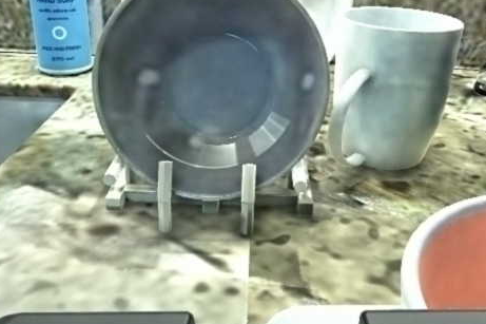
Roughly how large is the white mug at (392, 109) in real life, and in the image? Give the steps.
Real span ≈ 13.7 cm
Edges: (388, 169), (401, 8)
Span in the image = √((401 − 388)² + (169 − 8)²) = 162 px
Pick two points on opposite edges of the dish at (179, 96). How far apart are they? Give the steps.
Real span ≈ 14.6 cm
Edges: (91, 81), (329, 81)
Span in the image = 329 − 91 = 238 px
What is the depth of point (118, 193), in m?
0.331
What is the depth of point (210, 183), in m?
0.325
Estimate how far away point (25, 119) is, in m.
0.550
